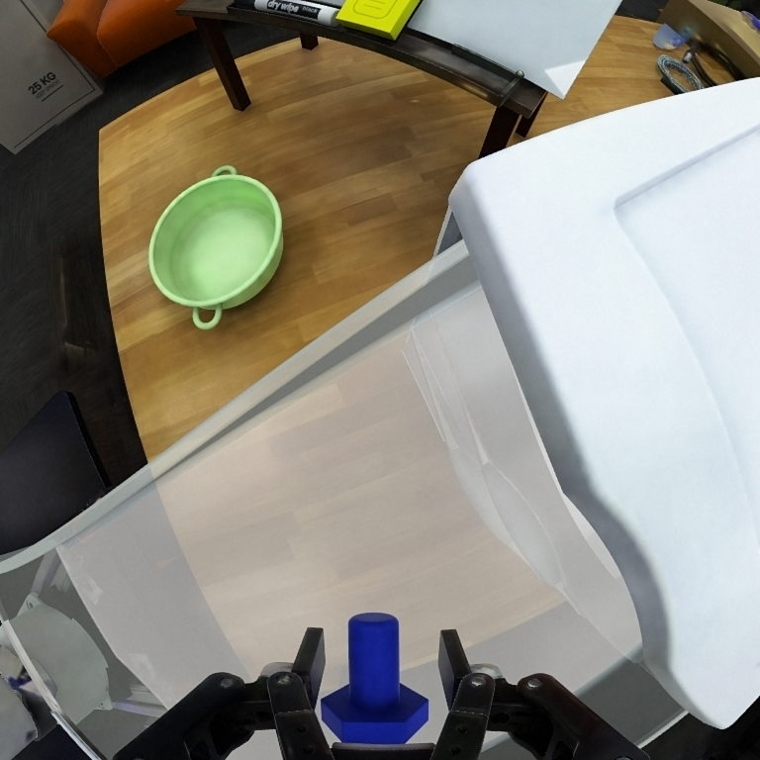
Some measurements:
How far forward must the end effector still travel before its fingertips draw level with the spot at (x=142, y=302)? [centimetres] Approximately 23.9 cm.
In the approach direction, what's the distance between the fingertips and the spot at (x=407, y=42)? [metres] The spot at (x=407, y=42): 0.039 m.
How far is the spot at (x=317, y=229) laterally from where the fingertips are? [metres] Best guess: 0.072 m left.
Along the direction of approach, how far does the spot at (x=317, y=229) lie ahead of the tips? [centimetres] 24.0 cm ahead.
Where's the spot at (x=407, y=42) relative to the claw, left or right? Pretty sure it's right.
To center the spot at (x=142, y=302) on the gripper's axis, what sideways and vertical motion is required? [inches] The gripper should go 11.5 in left and 9.3 in up.
